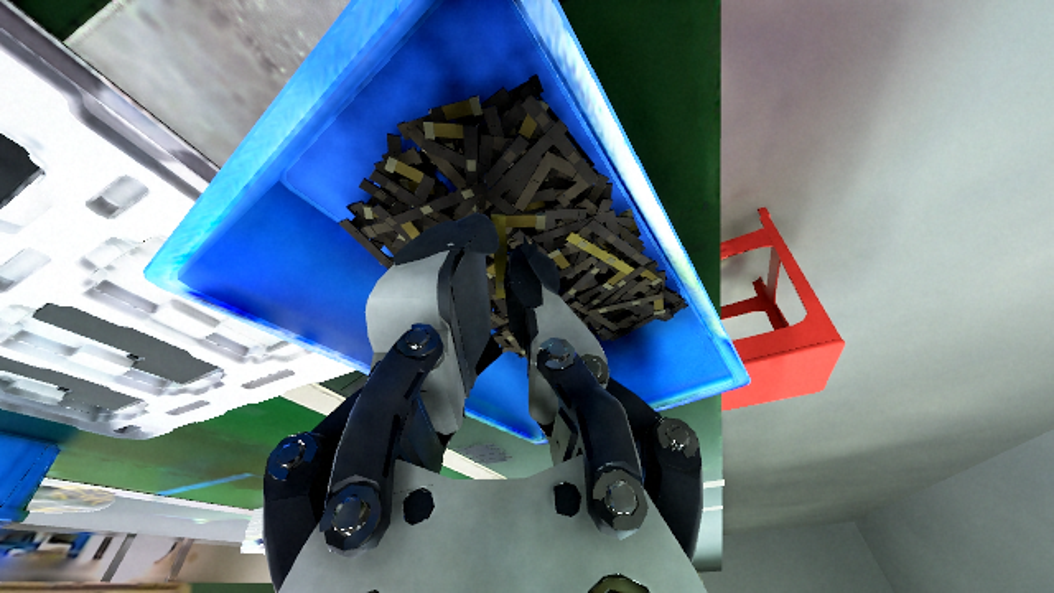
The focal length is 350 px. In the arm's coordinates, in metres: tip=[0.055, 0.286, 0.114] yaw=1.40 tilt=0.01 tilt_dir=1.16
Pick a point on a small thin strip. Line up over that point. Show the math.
Small thin strip: pixel (582, 244)
Where the gripper would land: (500, 216)
Gap right in the image ~ 0.036 m
Gap up in the image ~ -0.012 m
Image right, in the arm's axes = (cos(yaw), sin(yaw)) = (cos(1.40), sin(1.40)) = (0.170, 0.985)
Image up, in the arm's axes = (-sin(yaw), cos(yaw)) = (-0.985, 0.170)
Move = gap right * image right + gap up * image up = 0.036 * (0.170, 0.985) + (-0.012) * (-0.985, 0.170) = (0.018, 0.033) m
Goal = tip + move = (0.055, 0.286) + (0.018, 0.033) = (0.073, 0.319) m
Distance to move = sqrt(0.018**2 + 0.033**2) = 0.038 m
Lined up to begin with (within 0.02 m)? 0.038 >= 0.02, so no
